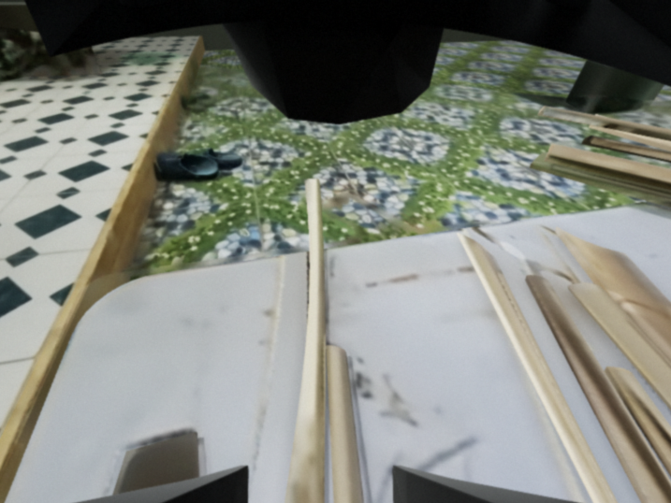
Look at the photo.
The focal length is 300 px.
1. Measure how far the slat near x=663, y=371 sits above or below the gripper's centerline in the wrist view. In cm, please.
Up 3 cm.
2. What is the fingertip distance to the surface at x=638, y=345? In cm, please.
18 cm.
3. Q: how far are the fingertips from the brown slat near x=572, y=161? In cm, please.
36 cm.
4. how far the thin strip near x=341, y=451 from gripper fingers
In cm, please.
3 cm.
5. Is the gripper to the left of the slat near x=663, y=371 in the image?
Yes.
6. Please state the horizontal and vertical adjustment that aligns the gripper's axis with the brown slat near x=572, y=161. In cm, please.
Right 25 cm, then up 20 cm.
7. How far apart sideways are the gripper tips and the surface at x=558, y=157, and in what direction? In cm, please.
Right 24 cm.
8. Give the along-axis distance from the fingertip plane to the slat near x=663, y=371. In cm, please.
4 cm.
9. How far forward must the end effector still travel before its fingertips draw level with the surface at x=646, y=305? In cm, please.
8 cm.
